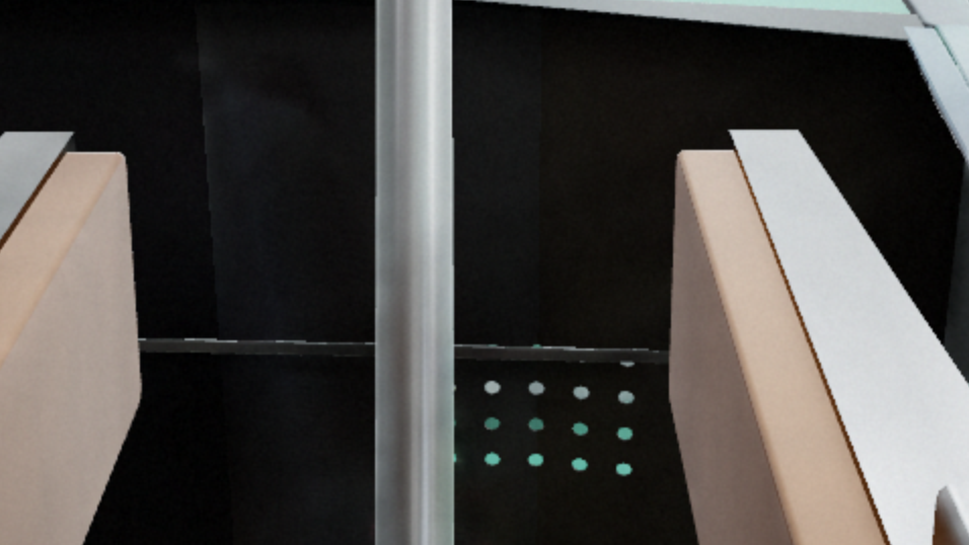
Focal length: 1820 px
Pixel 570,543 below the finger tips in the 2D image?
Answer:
yes
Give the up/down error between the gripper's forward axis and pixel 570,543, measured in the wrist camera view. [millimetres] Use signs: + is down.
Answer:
151
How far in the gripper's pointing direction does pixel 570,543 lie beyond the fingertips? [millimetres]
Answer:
220
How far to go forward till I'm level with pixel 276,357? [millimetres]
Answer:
219
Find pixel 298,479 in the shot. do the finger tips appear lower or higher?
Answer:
higher
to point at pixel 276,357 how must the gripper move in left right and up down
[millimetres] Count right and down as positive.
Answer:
[-36, 110]
